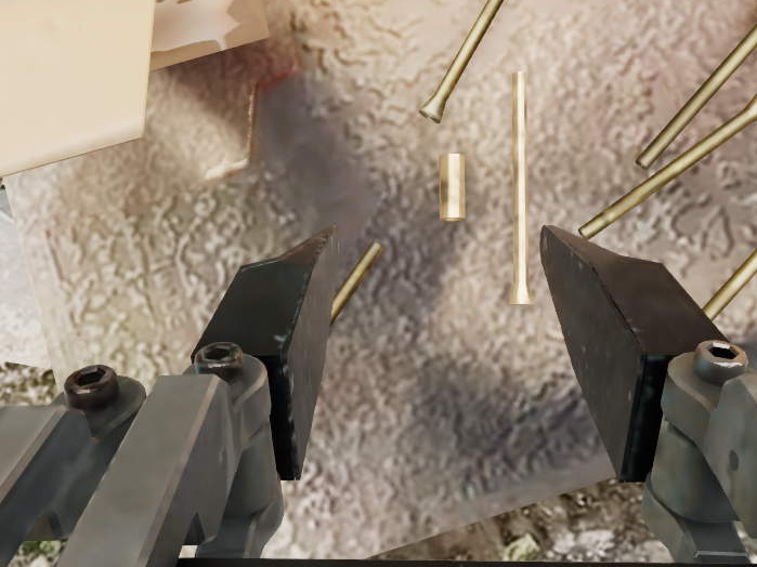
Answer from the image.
**Question:** Give the lateral move that would center the gripper on the long gold rod at <519, 147>. (in m) No need to be exact.
**Answer:** 0.03 meters to the right

**Question:** State whether the long brass rod at <650, 185> appears left or right of the gripper.
**Answer:** Right

**Question:** teleop check: sideways distance from claw to pixel <712, 82> (m)? No need to be exact.
**Answer:** 0.09 meters to the right

**Question:** How far should I advance the hand so its fingertips are level with the long brass rod at <650, 185> (m)? No need to be exact.
**Answer:** 0.07 meters

